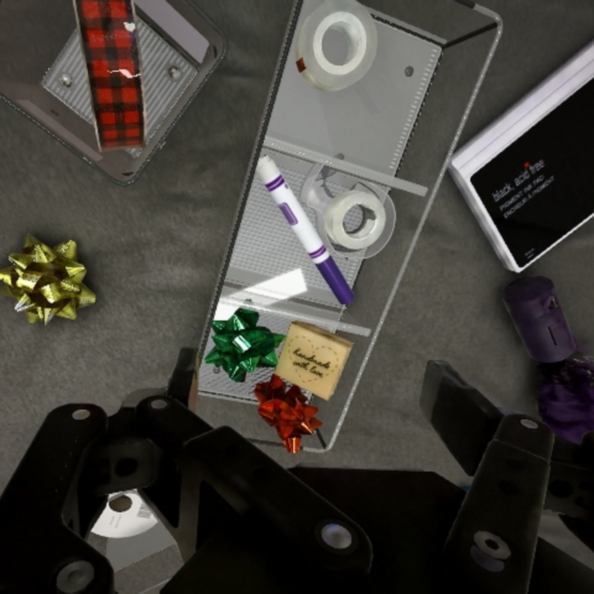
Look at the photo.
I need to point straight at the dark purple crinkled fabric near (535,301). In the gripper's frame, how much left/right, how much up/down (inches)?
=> Right 8.7 inches, then down 1.2 inches.
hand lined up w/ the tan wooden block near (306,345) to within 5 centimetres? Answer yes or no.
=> No.
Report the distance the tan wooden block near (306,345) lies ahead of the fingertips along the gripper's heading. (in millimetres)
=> About 160 millimetres.
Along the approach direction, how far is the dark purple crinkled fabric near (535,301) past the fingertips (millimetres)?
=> About 174 millimetres.
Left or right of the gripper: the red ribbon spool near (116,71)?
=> Left.
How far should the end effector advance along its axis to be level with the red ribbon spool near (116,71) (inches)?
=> About 2.7 inches.
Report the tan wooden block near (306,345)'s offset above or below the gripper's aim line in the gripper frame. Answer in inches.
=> Down 2.5 inches.
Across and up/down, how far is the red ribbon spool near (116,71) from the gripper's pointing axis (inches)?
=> Left 3.4 inches, then up 4.7 inches.
